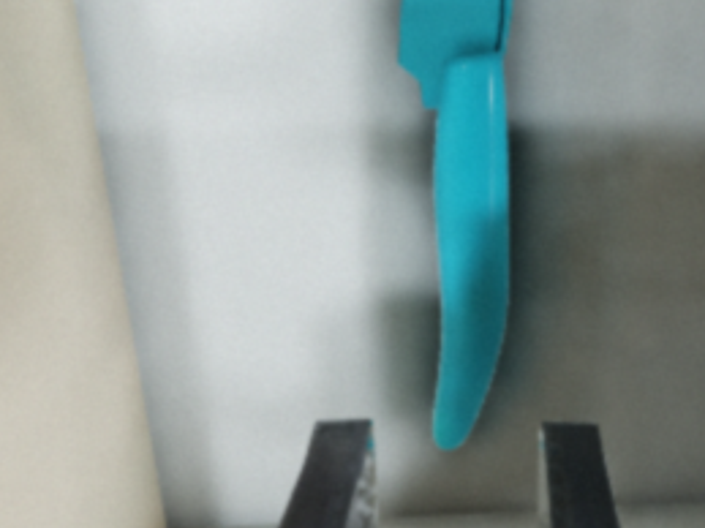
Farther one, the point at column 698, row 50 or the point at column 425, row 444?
the point at column 425, row 444
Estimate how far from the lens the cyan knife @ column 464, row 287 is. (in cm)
approximately 20.5 cm
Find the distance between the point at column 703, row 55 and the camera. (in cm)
approximately 19.4 cm
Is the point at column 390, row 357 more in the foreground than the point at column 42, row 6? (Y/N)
N
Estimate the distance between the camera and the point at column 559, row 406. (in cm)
approximately 23.1 cm
